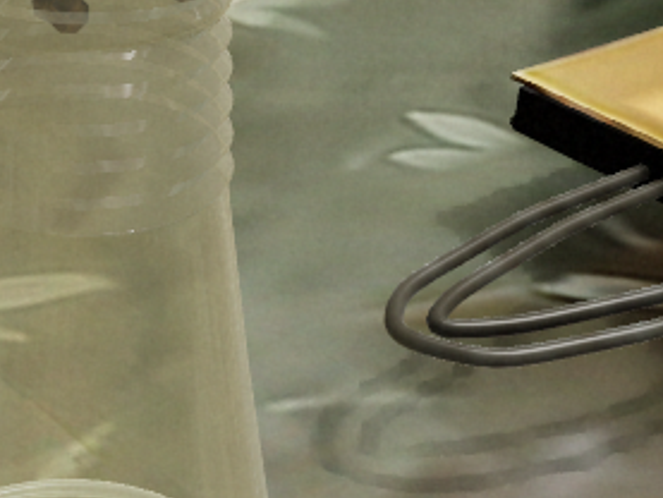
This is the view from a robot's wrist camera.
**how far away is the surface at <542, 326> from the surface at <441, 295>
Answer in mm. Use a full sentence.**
The surface at <542, 326> lies at a distance from the surface at <441, 295> of about 19 mm.

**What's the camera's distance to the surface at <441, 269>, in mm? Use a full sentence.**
The estimated depth of the surface at <441, 269> from the camera is 313 mm.

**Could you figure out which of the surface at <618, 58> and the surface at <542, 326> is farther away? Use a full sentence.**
Between the surface at <618, 58> and the surface at <542, 326>, the greater distance from the camera belongs to the surface at <618, 58>.

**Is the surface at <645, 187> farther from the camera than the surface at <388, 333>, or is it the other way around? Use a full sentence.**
Comparing the surface at <645, 187> with the surface at <388, 333>, the object at greater depth is the surface at <645, 187>.

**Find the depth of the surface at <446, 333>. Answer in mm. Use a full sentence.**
In this image, the depth of the surface at <446, 333> is roughly 296 mm.

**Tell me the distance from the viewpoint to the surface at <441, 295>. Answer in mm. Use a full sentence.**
The range from the camera to the surface at <441, 295> is 305 mm.

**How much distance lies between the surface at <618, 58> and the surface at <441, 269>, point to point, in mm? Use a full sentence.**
Taking depth into account, the surface at <618, 58> and the surface at <441, 269> are 101 mm apart.

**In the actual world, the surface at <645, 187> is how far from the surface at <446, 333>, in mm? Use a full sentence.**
Measured in 3D, the distance from the surface at <645, 187> to the surface at <446, 333> is 71 mm.

